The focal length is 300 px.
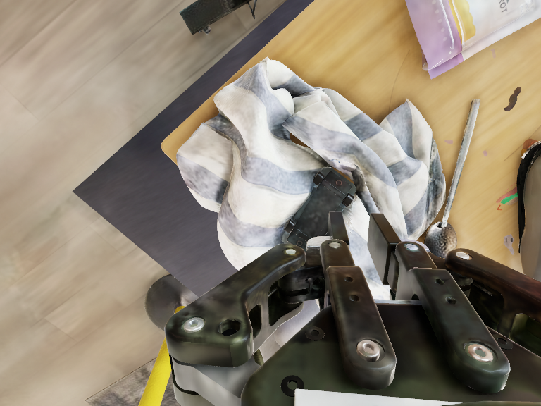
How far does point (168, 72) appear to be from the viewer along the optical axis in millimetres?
1082

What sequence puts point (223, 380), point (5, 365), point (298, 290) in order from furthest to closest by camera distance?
point (5, 365), point (298, 290), point (223, 380)

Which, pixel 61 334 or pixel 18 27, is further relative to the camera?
pixel 61 334

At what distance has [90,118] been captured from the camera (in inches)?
44.36

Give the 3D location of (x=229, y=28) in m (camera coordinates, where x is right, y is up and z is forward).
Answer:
(-0.131, 0.588, 1.040)

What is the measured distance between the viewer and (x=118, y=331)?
4.739 feet

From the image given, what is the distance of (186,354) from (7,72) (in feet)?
4.490

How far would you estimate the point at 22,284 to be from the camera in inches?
52.74

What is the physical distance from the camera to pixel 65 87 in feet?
3.578

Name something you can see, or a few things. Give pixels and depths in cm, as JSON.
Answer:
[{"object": "metal spoon", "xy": [435, 237], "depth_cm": 28.8}]

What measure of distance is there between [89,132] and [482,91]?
4.020 ft

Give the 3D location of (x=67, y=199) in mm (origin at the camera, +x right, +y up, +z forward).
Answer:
(-758, 15, 1223)

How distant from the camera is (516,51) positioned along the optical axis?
233 millimetres

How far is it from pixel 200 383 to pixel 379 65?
0.795ft

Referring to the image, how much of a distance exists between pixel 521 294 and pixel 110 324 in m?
1.633

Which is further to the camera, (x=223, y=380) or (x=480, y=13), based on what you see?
(x=480, y=13)

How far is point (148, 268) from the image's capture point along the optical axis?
1.340 m

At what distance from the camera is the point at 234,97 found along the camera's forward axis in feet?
0.647
